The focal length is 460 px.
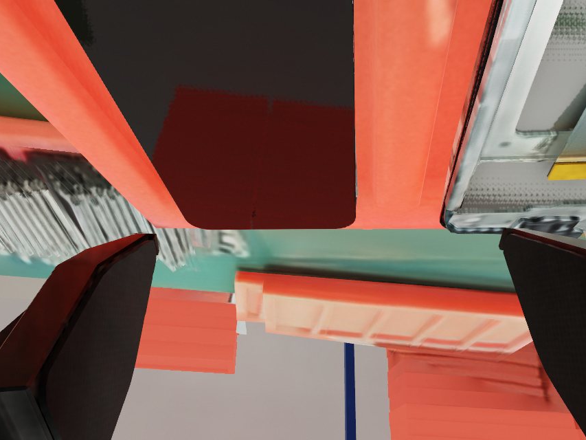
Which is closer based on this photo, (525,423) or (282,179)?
(282,179)

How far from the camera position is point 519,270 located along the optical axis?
10.1cm

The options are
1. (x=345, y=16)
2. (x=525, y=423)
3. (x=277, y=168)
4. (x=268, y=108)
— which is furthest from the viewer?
(x=525, y=423)

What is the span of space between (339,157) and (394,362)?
155.7 cm

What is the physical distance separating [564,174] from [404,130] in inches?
2.02

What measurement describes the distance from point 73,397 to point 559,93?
5.26 inches

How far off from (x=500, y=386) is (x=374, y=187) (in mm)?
1538

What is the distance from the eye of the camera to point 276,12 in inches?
4.37

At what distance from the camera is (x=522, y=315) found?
778mm

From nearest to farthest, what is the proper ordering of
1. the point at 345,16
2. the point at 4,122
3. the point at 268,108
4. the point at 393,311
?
the point at 345,16 → the point at 268,108 → the point at 4,122 → the point at 393,311

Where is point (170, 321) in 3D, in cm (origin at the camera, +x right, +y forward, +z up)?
(-39.7, 147.8, -32.7)

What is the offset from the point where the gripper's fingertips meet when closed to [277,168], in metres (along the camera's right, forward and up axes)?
(-0.016, 0.052, 0.023)

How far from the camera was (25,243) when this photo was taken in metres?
0.60

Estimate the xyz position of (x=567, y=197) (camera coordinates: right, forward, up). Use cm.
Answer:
(9.8, 16.2, 0.8)

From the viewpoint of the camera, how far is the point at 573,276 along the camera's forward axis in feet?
0.27

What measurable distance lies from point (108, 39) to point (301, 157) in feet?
0.22

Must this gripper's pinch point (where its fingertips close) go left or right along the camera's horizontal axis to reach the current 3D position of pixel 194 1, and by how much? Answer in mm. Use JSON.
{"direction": "left", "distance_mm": 34}

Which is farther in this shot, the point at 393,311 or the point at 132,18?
the point at 393,311

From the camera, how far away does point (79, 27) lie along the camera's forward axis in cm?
11.8

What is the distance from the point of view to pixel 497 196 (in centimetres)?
16.5

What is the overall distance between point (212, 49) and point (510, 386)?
1.64 meters

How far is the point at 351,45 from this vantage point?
11.7 cm

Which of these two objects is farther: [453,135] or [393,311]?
[393,311]

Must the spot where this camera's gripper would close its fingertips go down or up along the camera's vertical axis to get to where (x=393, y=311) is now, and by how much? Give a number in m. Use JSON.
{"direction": "down", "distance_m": 0.158}

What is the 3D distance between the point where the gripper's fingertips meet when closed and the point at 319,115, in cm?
4.7

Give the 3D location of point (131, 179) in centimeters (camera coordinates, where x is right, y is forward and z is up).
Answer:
(-6.4, 18.2, 1.6)

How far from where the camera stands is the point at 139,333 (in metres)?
0.10
